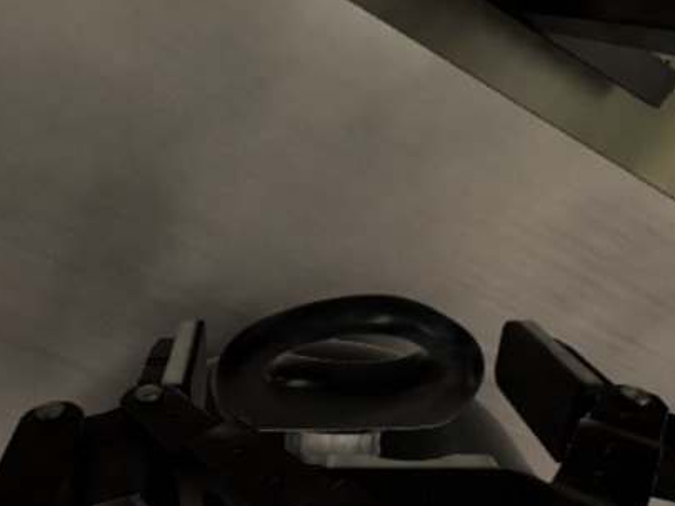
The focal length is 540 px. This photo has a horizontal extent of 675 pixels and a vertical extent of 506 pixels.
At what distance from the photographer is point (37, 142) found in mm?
216

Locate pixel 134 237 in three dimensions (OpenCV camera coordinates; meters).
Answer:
(-0.095, -0.007, 0.240)

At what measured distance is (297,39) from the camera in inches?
8.45

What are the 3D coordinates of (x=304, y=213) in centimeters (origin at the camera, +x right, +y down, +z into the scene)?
(-1.7, -1.7, 24.7)

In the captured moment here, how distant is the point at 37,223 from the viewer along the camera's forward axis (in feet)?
0.757

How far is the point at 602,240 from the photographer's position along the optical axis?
0.274m

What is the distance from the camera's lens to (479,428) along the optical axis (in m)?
0.233

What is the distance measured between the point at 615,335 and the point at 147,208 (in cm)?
24.4

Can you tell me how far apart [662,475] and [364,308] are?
0.229 feet

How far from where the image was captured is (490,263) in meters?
0.272

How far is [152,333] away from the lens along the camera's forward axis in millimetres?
264

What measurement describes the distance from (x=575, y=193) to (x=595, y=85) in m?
1.066

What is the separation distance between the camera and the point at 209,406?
21.5 centimetres

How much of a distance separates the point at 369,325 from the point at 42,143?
6.52 inches

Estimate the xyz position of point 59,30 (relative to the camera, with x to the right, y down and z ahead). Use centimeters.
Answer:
(-10.7, -8.5, 20.0)

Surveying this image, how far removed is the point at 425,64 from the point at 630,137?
119.2 cm

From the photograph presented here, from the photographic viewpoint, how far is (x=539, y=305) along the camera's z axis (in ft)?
0.939
